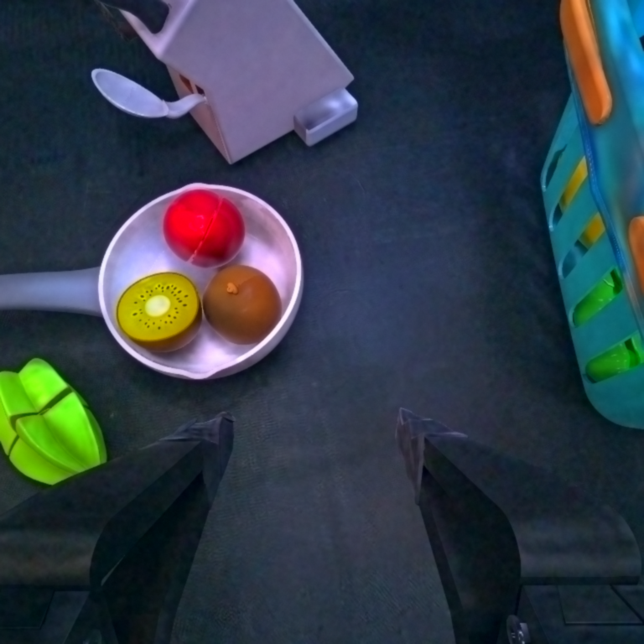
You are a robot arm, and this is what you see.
Work out which of the toy spoon at 127,94 and the spot at pixel 492,556 is closer to the camera.
spot at pixel 492,556

What's the straight distance from the spot at pixel 67,234 over to the round brown fruit at 231,308? Answer in millimeters. Leave out the unit.
144

I need to know: is the kiwi at 153,317 over 100 mm from the camera?
yes

